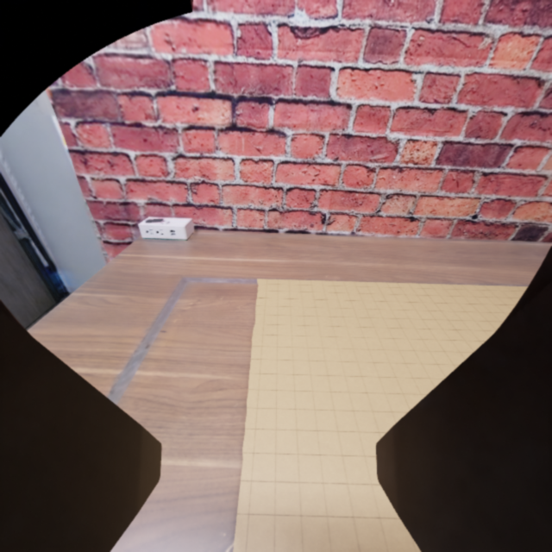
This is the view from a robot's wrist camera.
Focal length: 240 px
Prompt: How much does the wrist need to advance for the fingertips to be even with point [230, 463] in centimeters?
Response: 20.1 cm

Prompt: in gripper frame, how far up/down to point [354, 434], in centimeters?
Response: 10.6 cm down

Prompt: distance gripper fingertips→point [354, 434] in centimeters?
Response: 26.7 cm

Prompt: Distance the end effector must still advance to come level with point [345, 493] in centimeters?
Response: 18.2 cm

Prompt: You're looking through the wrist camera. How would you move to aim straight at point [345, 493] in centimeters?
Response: 7.4 cm right / 14.2 cm down

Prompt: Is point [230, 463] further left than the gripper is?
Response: yes

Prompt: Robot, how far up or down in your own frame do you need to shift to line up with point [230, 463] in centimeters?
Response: 12.4 cm down

